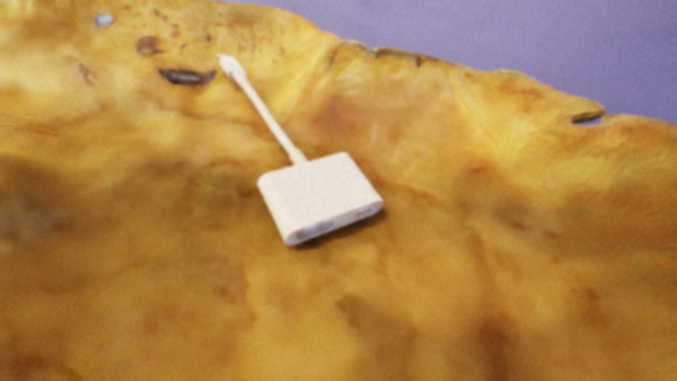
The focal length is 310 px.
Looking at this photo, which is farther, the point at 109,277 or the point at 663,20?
the point at 663,20

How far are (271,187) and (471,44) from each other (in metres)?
0.254

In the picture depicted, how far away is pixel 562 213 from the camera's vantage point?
0.101 metres

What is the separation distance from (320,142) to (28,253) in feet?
0.321

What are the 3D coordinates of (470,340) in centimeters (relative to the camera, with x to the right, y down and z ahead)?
(3.3, 3.8, 7.8)

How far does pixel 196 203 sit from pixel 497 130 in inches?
4.75

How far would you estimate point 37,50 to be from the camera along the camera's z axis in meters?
0.128

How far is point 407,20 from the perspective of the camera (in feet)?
1.016

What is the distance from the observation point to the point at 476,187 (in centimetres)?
11.6

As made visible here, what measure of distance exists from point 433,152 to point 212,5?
145mm

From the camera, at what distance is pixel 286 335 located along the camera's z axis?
3.01 inches

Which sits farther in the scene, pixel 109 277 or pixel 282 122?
pixel 282 122

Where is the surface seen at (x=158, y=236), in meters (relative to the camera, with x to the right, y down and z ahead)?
(-0.054, 0.014, 0.094)

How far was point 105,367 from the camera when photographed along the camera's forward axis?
0.065m

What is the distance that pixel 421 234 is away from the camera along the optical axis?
0.353 ft

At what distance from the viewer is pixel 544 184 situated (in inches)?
4.22

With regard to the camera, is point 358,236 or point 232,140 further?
point 232,140
